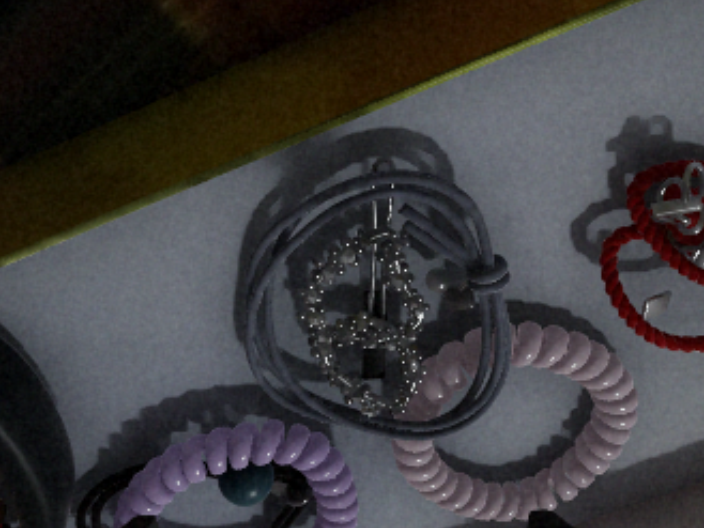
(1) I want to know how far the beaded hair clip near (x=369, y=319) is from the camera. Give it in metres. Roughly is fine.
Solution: 0.15 metres
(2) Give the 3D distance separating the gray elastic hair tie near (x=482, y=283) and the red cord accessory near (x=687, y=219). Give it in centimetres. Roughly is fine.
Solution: 4 centimetres
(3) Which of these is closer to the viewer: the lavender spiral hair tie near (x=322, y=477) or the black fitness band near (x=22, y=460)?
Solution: The black fitness band
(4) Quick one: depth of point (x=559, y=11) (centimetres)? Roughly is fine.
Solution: 10 centimetres
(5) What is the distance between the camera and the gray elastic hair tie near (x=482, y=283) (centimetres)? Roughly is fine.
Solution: 14 centimetres
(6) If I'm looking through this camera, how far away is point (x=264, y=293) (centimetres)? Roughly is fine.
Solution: 15 centimetres
